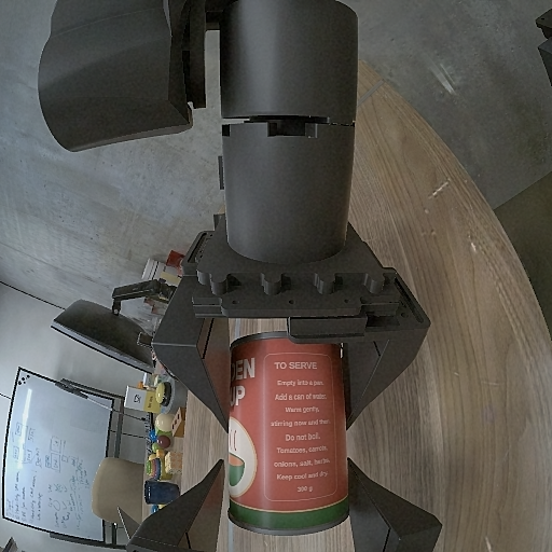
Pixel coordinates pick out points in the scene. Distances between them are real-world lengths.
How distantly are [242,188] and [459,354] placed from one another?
0.715 ft

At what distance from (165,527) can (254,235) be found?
12.7cm

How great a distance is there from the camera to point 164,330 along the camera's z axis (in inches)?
4.26

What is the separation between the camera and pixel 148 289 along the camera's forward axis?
91.3 cm

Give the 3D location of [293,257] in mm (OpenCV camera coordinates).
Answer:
(7, -7, 107)

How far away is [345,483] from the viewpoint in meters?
0.109

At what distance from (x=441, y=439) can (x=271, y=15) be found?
0.286 metres

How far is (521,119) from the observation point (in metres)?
0.558

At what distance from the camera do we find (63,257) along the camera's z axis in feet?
4.227

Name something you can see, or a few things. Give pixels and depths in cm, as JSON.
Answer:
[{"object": "dark blue cup", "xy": [151, 491], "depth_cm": 58.2}, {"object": "yellow push button", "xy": [163, 391], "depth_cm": 78.9}, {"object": "soup can", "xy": [280, 414], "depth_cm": 11.5}]

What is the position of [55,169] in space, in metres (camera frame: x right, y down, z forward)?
(-0.890, -0.429, 0.804)

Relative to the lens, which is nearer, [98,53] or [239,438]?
[98,53]

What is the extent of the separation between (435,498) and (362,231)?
0.316 meters

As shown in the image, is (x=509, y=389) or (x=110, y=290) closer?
(x=509, y=389)

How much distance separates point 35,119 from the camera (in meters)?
0.602

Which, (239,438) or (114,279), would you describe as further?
(114,279)

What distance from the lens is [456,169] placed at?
0.246m

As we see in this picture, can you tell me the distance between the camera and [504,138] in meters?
0.640
